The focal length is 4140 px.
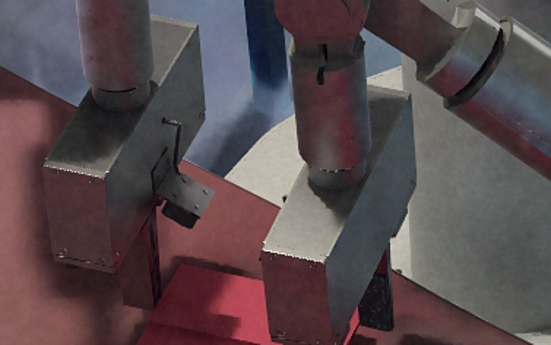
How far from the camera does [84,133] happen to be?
2.67m

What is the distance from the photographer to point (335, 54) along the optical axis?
2.56 m

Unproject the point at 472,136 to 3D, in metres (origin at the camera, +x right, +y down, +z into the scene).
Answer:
(0.143, -0.026, 3.000)

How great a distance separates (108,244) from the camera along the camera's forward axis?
267.3 centimetres

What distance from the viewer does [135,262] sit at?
2.79 m

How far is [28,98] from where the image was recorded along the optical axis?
3.02m

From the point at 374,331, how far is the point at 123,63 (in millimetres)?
298

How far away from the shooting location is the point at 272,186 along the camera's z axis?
3281 mm

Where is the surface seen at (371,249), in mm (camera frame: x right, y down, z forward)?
(62, 49, 2669)

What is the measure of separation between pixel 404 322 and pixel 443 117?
8.89 inches

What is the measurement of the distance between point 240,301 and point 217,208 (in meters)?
0.13

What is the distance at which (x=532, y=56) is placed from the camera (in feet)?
8.46

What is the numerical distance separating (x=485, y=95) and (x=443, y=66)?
0.03 m

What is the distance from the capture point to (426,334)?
2.82m

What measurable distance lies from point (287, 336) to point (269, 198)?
2.104ft

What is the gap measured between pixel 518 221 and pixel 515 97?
1.599ft

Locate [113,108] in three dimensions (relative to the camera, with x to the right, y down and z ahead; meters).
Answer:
(-0.105, -0.041, 2.685)

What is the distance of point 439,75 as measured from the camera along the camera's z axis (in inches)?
101.27
